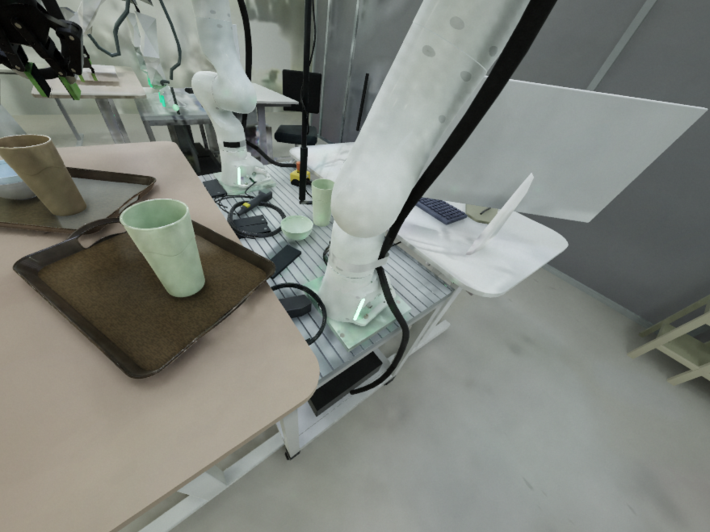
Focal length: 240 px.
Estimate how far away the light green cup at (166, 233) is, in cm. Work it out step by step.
Actual span ≈ 16.9 cm
Opposite edges: (145, 201), (202, 287)
Span in the image = √((202 - 145)² + (287 - 201)²) = 103 px
Distance from the camera = focal length · actual span / span in the image = 240 · 16.9 / 103 = 39.4 cm
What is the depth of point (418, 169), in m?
0.337
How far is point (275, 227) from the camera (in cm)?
91.1
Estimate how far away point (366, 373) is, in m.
1.066
